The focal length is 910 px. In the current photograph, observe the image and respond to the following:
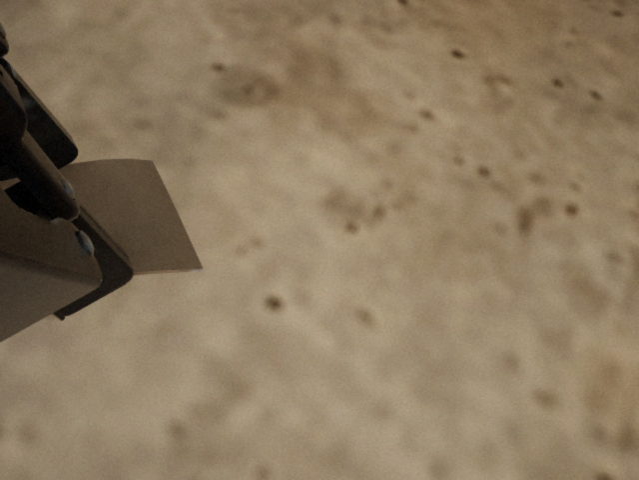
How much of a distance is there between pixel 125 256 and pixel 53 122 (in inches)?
1.56

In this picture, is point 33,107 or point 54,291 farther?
point 33,107

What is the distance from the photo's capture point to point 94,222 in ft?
0.665

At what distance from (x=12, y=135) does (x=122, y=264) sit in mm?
58

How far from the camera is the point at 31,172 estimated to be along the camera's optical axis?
0.553ft

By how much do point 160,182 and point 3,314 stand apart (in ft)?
0.359

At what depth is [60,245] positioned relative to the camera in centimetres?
15.0

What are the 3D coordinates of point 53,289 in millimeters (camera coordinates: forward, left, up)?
(150, 44, -8)

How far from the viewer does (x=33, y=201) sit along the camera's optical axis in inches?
6.83

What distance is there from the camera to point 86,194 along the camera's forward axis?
0.239 m

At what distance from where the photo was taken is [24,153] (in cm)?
16.6

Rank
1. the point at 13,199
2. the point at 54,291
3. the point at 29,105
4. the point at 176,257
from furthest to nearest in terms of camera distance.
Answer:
the point at 176,257
the point at 29,105
the point at 13,199
the point at 54,291

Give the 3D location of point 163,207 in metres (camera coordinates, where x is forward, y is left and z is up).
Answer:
(0.247, 0.042, 0.009)

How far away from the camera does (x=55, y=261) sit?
14.2 centimetres

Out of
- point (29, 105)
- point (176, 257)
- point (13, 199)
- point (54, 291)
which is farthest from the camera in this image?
point (176, 257)

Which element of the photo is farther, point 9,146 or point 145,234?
point 145,234

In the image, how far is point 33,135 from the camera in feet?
0.744

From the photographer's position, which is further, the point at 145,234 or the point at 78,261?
the point at 145,234

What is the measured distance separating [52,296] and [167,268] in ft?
0.262

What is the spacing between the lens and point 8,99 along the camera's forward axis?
0.157 meters

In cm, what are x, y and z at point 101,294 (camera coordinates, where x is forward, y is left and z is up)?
(21.9, 5.2, -1.3)

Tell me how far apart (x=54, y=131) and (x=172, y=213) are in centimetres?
3.8

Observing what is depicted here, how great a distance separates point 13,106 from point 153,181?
9.4 cm
